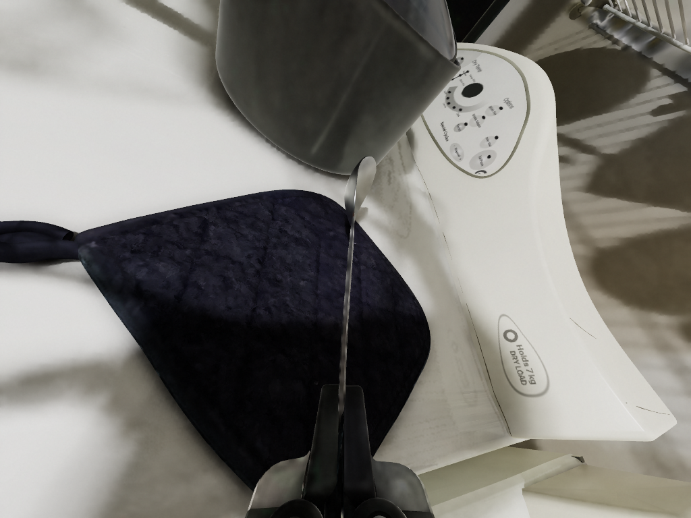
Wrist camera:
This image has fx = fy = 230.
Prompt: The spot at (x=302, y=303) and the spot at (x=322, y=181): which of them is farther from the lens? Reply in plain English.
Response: For the spot at (x=302, y=303) versus the spot at (x=322, y=181), the deeper object is the spot at (x=322, y=181).

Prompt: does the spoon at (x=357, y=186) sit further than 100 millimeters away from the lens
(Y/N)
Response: Y

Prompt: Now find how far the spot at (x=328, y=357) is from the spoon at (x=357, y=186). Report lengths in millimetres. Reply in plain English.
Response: The vector from the spoon at (x=357, y=186) to the spot at (x=328, y=357) has a length of 112 millimeters.

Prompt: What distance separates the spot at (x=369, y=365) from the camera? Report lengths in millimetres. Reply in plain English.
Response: The camera is separated from the spot at (x=369, y=365) by 140 millimeters.

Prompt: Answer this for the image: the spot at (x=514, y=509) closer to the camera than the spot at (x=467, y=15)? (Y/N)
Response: Y

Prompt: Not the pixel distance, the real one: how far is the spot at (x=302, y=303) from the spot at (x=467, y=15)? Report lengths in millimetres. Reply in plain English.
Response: The spot at (x=467, y=15) lies at a distance from the spot at (x=302, y=303) of about 1939 millimeters.

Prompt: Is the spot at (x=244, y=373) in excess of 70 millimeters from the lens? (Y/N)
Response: Y

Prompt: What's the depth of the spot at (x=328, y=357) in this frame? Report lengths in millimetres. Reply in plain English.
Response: The spot at (x=328, y=357) appears at a camera distance of 127 millimeters.

